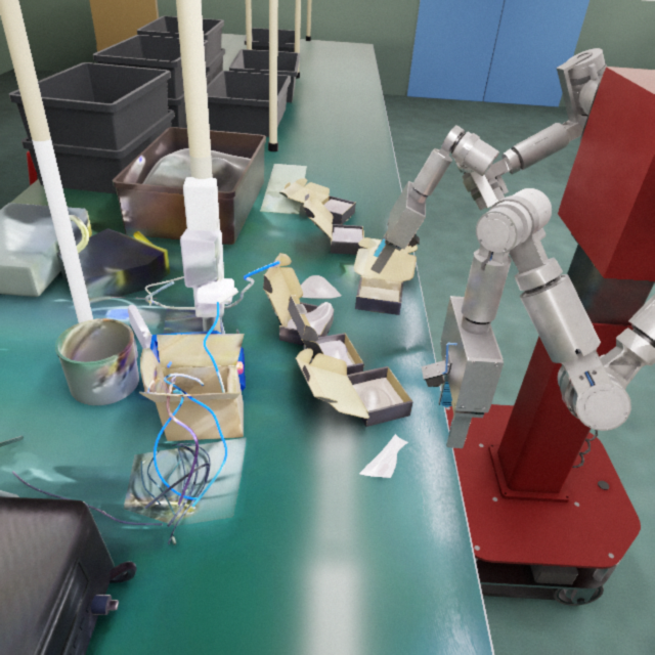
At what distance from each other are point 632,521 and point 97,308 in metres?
1.365

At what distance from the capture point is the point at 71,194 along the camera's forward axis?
5.517 ft

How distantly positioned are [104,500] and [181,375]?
22.4 centimetres

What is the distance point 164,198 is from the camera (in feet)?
4.675

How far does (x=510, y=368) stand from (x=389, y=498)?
159.7 centimetres

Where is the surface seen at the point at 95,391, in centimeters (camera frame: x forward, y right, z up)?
(96.6, -40.1, -11.1)

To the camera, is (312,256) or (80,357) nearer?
(80,357)

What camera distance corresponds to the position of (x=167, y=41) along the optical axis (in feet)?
7.734

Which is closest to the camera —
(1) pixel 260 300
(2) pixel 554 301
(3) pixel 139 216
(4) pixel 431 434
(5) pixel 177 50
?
(2) pixel 554 301

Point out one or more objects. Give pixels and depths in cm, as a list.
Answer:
- grey tub (90,353): 105.0 cm
- cardboard box (325,381): 97.1 cm
- plastic packet (383,465): 90.5 cm

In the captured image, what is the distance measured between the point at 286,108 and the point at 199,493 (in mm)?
2117

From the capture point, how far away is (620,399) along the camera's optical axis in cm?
67.0

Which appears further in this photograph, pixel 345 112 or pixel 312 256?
pixel 345 112

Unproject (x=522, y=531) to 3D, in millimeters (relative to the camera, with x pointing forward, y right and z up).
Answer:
(1328, 464, -486)

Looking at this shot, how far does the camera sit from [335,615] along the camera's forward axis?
0.717 meters

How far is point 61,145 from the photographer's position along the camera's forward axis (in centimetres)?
161.8

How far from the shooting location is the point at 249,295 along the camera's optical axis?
130.1cm

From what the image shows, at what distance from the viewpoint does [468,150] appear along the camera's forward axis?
1.043m
